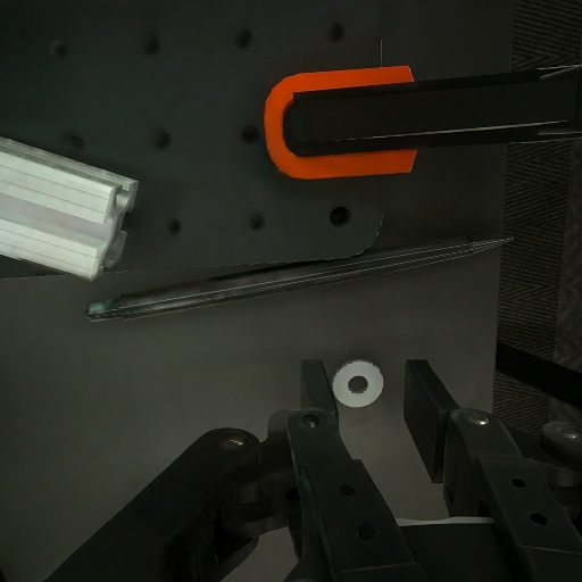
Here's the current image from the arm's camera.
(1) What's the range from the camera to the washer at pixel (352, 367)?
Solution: 0.180 m
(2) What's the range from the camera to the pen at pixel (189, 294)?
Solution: 0.164 m
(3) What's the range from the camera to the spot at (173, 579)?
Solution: 0.092 m
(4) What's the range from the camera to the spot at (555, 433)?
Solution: 0.122 m
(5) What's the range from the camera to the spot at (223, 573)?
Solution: 0.109 m
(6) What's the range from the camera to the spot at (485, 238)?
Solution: 0.164 m
